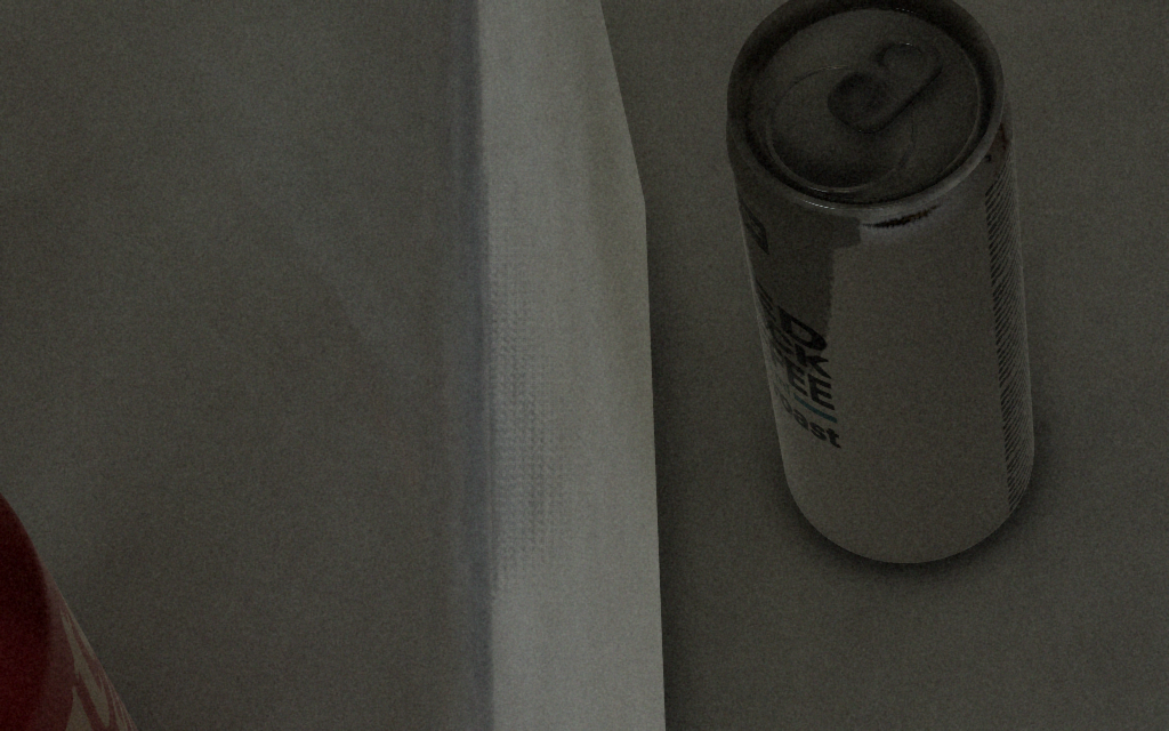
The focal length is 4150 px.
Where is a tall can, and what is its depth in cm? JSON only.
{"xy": [843, 109], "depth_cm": 81.1}
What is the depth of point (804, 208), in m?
0.804
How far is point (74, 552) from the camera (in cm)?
60.4
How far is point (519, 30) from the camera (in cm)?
71.4
